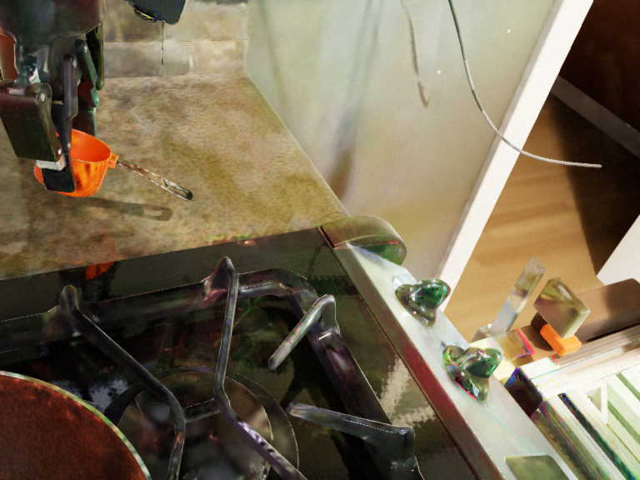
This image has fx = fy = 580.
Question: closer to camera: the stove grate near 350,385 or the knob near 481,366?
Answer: the stove grate

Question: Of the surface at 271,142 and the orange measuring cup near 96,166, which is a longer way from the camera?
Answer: the surface at 271,142

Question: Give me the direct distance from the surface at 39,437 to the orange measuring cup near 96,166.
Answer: 9.4 inches

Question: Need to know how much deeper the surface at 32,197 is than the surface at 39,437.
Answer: 9.0 inches

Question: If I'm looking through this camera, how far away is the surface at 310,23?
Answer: 29.0 inches

